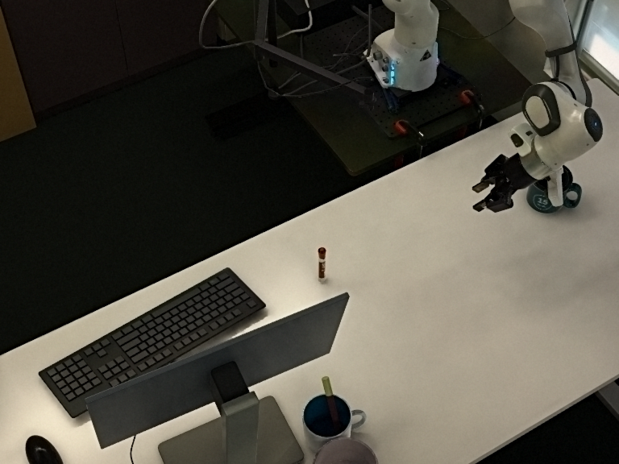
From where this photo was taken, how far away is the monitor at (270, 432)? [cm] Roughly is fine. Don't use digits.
two hundred fourteen centimetres
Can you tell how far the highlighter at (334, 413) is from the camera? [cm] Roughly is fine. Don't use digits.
two hundred ten centimetres
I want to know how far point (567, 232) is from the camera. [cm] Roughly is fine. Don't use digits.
two hundred forty-eight centimetres
